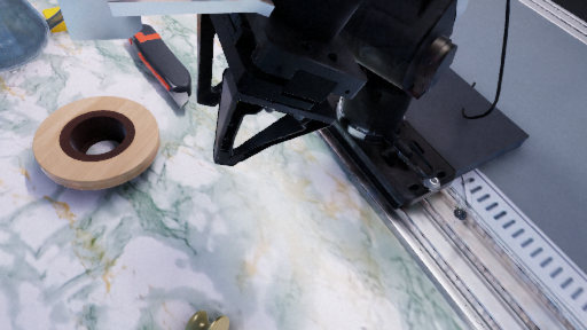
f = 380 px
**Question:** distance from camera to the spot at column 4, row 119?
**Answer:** around 361mm

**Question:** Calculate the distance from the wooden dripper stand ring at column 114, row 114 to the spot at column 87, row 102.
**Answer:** around 29mm

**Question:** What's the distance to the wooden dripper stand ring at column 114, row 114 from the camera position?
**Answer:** around 348mm

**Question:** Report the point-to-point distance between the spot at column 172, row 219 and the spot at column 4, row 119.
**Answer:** around 197mm

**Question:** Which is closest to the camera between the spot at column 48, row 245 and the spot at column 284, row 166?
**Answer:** the spot at column 48, row 245

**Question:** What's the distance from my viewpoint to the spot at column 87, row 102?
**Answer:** around 352mm

